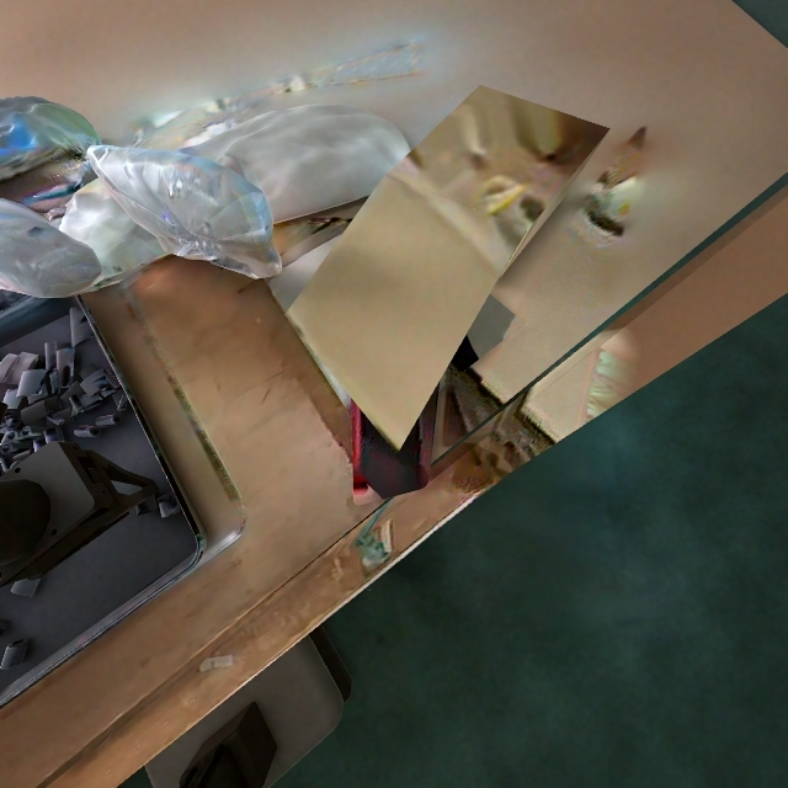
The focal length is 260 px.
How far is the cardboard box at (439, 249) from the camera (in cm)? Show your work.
Physical size: about 17.2 cm
Edge pixels: (365, 200), (494, 285)
Apparent size = sqrt((494 - 365)^2 + (285 - 200)^2) = 154 px
Distance = focal length * physical size / apparent size = 260 * 17.2 / 154 = 29.0 cm
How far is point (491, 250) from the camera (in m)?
0.279
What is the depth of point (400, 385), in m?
0.253
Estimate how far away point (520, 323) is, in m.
0.356
